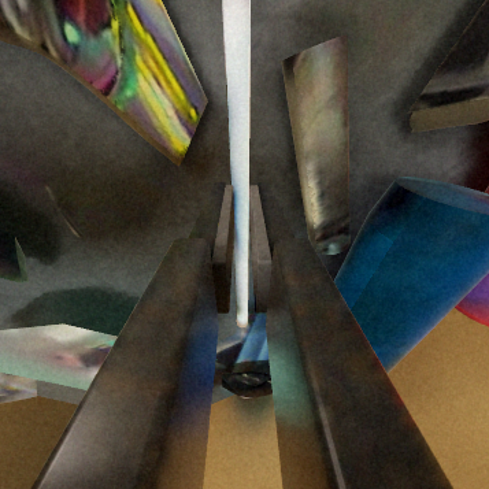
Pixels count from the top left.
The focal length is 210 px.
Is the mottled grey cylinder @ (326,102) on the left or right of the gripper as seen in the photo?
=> The answer is right.
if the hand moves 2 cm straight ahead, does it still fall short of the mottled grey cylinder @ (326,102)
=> Yes.
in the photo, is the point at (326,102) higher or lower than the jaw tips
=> The point at (326,102) is higher in the photo.
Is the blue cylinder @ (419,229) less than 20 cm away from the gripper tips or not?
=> Yes.
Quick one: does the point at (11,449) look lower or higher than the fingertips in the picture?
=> The point at (11,449) is lower in the picture.
